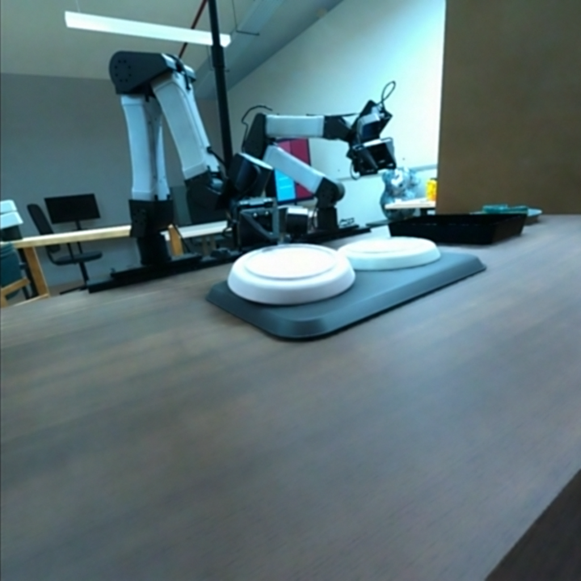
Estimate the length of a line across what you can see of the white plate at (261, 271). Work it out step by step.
True size ≈ 17.2 cm
Opposite edges: (229, 274), (354, 274)
Size in pixels = 354 - 229 = 125 px
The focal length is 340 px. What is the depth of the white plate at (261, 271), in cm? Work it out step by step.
Distance from the camera = focal length · true size / size in pixels = 340 · 17.2 / 125 = 46.8 cm
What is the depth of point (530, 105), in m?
0.96
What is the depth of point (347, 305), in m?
0.39
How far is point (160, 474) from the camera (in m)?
0.20
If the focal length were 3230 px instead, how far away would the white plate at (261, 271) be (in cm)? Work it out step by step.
Distance from the camera = focal length · true size / size in pixels = 3230 · 17.2 / 125 = 444.4 cm
